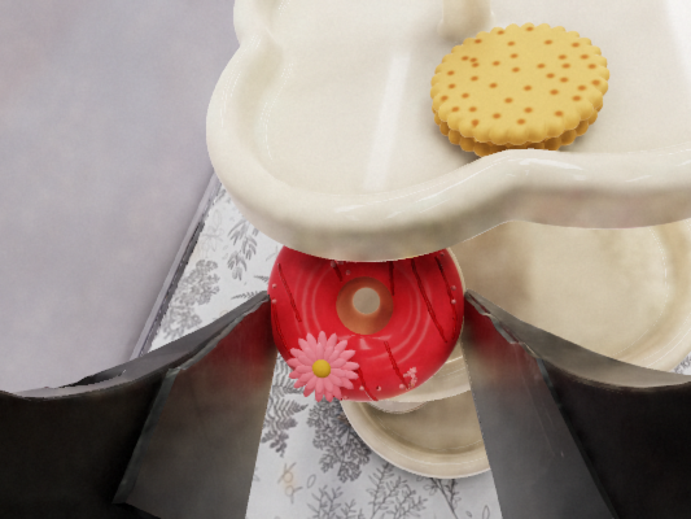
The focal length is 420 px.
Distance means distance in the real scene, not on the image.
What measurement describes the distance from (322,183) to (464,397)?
24.3 cm

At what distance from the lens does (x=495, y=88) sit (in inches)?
4.51

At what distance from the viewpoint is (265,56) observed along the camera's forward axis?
0.154 meters

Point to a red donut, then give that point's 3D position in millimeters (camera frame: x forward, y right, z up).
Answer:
(328,352), at (124, -5, -28)

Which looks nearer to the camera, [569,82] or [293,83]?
[569,82]

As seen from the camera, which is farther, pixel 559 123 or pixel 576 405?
pixel 559 123

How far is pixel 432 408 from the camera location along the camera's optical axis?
0.311 metres

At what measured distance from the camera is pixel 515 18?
0.143m

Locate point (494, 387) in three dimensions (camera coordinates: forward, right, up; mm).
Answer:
(107, 39, -33)

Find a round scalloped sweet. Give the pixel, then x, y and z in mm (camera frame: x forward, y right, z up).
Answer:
(514, 90), at (112, 47, 47)

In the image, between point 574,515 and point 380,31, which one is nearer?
point 574,515

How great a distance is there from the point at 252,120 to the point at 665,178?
122mm

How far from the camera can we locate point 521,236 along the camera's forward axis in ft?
0.735

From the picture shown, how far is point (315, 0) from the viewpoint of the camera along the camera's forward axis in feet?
0.598

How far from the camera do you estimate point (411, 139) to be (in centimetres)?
12.8

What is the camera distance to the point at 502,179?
98 millimetres

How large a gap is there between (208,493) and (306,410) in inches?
9.77

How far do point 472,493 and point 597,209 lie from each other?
25.9 cm

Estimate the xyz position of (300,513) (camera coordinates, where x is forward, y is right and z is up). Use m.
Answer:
(0.297, -0.032, -0.179)
